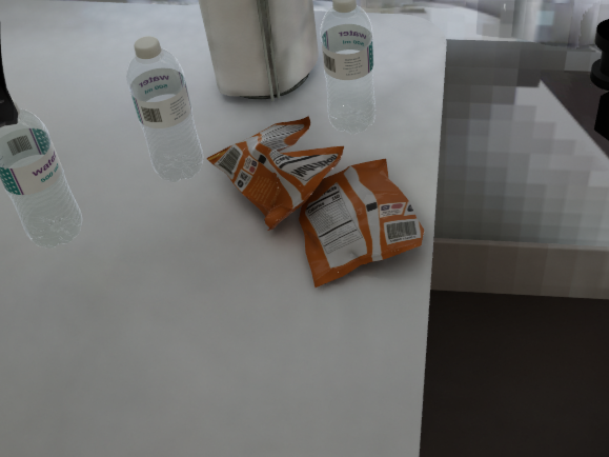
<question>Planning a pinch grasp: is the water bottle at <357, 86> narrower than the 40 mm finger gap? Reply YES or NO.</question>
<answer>NO</answer>
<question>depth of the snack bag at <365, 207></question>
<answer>962 mm</answer>
